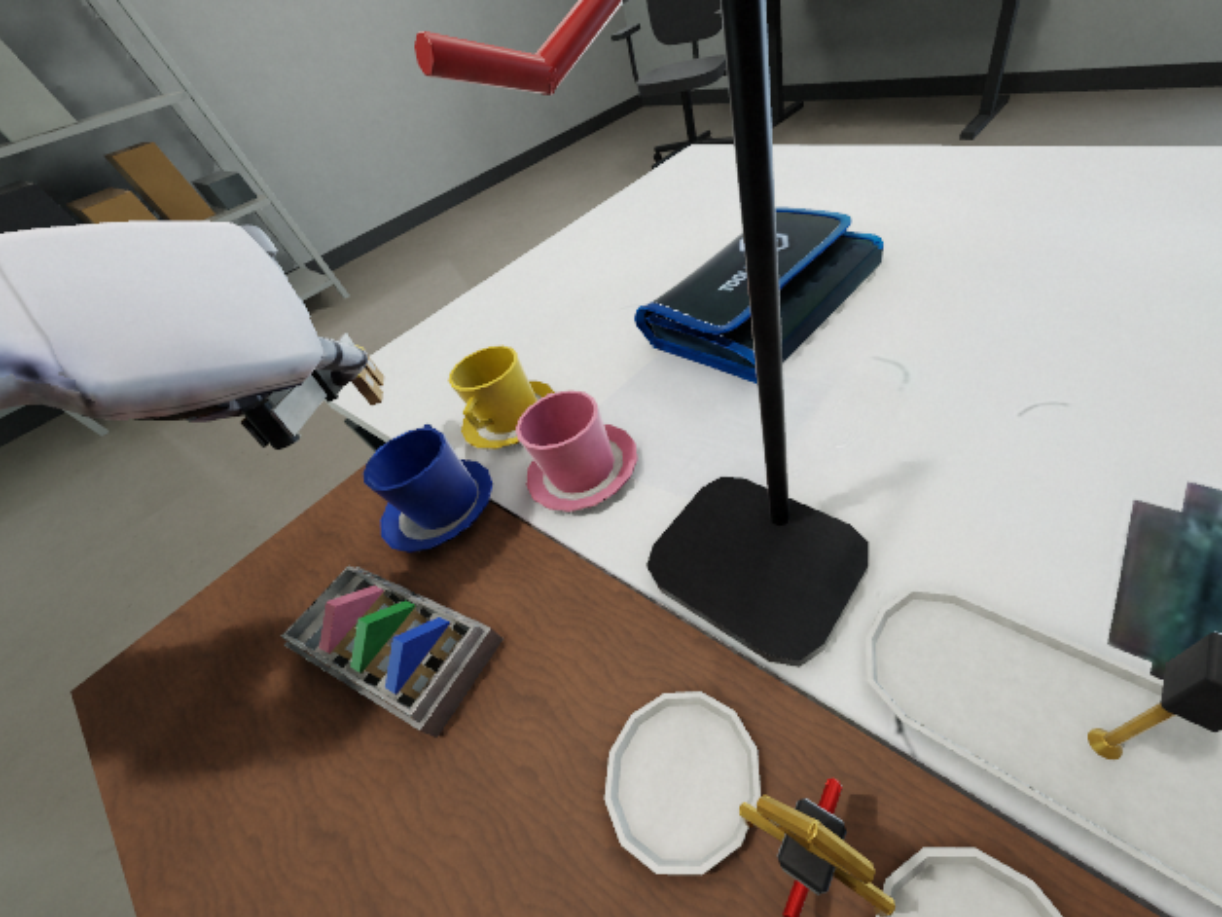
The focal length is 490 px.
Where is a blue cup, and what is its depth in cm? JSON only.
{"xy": [438, 481], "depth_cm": 35.8}
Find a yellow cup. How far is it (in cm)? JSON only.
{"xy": [501, 388], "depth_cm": 41.4}
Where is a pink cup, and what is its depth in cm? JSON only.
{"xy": [584, 460], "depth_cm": 35.8}
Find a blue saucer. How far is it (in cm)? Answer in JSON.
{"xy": [403, 538], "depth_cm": 38.2}
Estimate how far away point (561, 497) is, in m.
0.382
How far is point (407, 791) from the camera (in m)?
0.265
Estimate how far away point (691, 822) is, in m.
0.230
